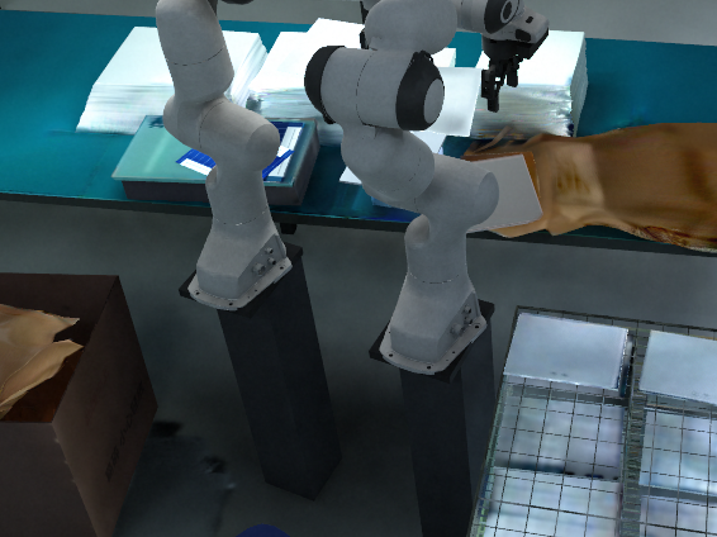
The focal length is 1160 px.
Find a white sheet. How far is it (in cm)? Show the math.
Location: (545, 348)
Opposite edges: (512, 343), (622, 359)
Span in the image = √((622 - 512)² + (359 - 343)²) = 111 px
Actual span ≈ 23.2 cm
Distance = focal length × actual span / span in the image = 1160 × 23.2 / 111 = 242.5 cm
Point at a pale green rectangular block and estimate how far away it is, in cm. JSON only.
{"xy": [153, 146], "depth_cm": 260.6}
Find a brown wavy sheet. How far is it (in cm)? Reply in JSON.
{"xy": [674, 186], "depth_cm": 252.8}
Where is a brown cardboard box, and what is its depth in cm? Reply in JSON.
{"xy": [20, 495], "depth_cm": 261.8}
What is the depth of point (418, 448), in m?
2.482
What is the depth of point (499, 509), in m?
2.135
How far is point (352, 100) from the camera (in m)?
1.719
